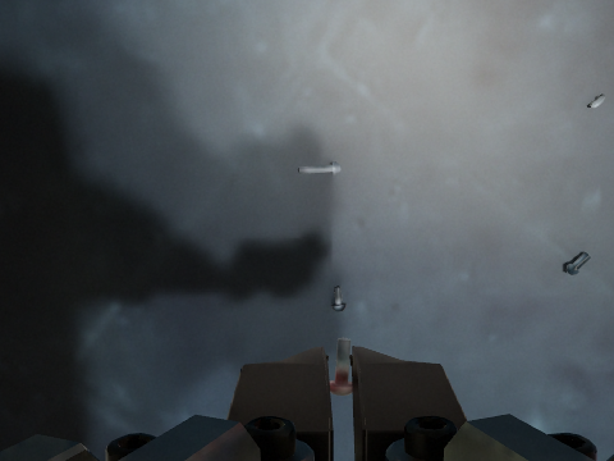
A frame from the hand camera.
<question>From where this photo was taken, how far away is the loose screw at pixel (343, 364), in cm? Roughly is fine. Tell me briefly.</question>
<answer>The camera is 14 centimeters from the loose screw at pixel (343, 364).</answer>
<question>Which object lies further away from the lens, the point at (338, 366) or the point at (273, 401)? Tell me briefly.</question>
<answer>the point at (338, 366)</answer>
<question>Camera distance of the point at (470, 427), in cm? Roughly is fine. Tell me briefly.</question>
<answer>That's 6 centimeters.</answer>
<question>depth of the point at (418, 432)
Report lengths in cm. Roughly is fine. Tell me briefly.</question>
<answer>7 centimeters, roughly.</answer>
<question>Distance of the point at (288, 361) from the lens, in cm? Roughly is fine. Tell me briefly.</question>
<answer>Roughly 11 centimeters.</answer>
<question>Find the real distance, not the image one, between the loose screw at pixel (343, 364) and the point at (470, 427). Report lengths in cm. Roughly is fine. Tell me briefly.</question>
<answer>I'd say 8 centimeters.</answer>
